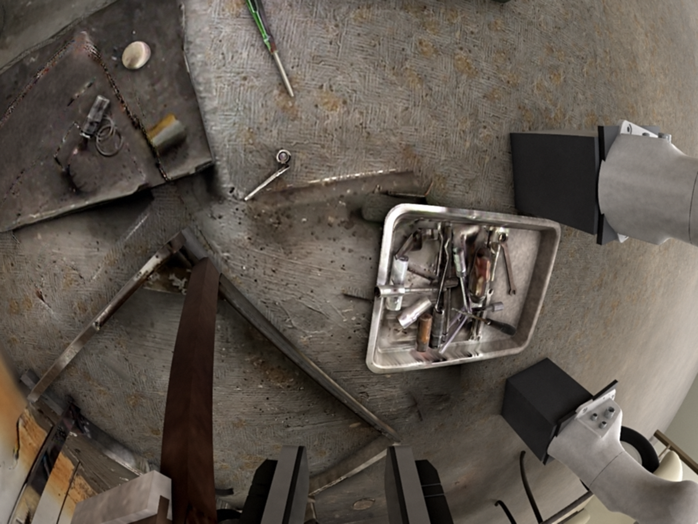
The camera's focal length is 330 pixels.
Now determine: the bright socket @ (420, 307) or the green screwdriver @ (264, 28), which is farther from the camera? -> The bright socket.
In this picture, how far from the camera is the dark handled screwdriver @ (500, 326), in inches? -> 24.2 in.
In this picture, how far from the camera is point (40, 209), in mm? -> 347 mm.
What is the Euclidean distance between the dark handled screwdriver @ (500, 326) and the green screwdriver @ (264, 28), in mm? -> 660 mm.
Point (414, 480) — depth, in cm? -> 7.4 cm.
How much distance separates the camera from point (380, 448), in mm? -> 642 mm.
